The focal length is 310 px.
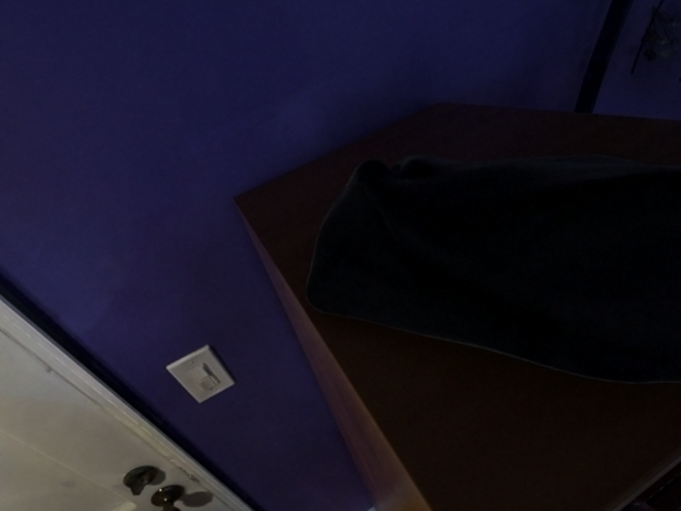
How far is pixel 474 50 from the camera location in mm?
517

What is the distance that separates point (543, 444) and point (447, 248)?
0.086 meters

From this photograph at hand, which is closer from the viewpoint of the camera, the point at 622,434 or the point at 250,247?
the point at 622,434

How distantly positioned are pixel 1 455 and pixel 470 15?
3.321ft

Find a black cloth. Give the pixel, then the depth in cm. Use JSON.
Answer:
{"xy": [463, 241], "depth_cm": 16.1}

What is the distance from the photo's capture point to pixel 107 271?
1.218 feet

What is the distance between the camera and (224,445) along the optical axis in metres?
0.665

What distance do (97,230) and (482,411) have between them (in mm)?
434

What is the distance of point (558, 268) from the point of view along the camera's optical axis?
138 millimetres

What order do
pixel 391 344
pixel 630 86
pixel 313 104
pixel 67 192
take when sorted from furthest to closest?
pixel 630 86, pixel 313 104, pixel 67 192, pixel 391 344

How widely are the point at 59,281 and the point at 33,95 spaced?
8.83 inches

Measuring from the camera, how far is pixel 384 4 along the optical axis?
409 mm

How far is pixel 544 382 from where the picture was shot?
0.524ft

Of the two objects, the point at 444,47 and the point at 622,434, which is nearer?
the point at 622,434

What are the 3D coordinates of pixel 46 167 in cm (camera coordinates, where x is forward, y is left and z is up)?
(28.9, 33.4, 10.0)

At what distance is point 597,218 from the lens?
13.3 centimetres

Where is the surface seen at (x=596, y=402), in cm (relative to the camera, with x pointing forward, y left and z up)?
(15.1, -10.1, -6.1)

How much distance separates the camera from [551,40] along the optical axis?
588mm
